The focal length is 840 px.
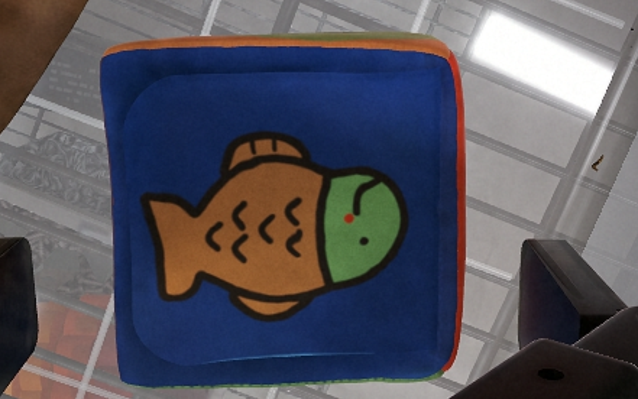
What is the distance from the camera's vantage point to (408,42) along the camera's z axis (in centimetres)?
18.0

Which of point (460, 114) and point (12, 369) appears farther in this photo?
point (460, 114)

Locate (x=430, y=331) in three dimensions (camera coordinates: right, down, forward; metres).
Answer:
(0.025, 0.030, 0.187)

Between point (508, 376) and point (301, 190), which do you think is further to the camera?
point (301, 190)

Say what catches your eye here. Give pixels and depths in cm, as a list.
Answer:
- toy cube (297, 204): 17.7 cm

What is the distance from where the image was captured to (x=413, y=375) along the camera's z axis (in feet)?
0.628

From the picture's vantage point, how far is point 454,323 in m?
0.189

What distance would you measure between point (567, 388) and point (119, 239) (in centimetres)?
12.8

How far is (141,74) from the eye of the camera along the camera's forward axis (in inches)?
7.00

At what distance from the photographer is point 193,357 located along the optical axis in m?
0.181

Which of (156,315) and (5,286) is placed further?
(156,315)

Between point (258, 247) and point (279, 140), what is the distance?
23mm

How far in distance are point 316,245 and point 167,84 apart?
0.046 meters

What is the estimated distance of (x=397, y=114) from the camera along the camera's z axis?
17.6 cm

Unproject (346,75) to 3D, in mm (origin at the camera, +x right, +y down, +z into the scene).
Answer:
(6, -26, 175)

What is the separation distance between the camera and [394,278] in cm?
18.2

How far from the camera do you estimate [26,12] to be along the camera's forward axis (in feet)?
0.708

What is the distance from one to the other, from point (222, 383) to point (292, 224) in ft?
0.143
